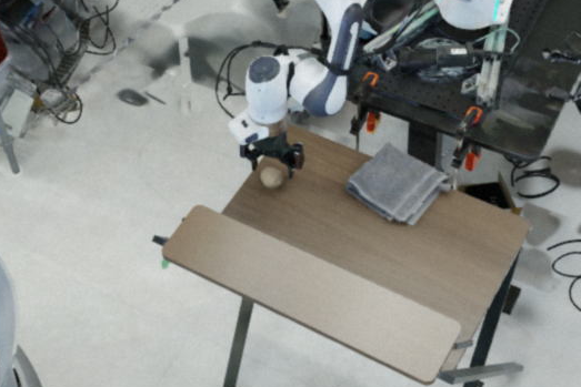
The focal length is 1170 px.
Determine the physical width of the grey cloth at (x=408, y=192). Report lengths in cm. Return JSON.
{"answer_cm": 18}
